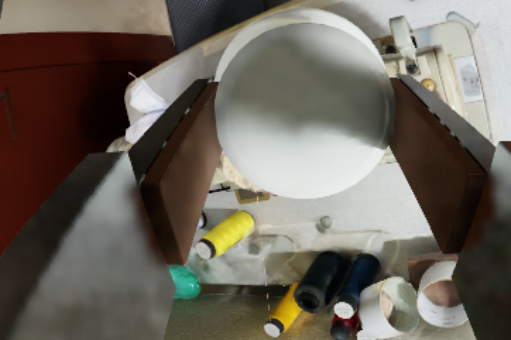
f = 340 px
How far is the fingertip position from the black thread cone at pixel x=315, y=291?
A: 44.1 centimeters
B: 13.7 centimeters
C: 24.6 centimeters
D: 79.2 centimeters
A: 44.1 centimeters
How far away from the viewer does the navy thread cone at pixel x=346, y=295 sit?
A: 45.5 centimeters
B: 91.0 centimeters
A: 45.5 centimeters
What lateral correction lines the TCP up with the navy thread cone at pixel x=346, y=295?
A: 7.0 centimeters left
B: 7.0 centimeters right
B: 7.0 centimeters right
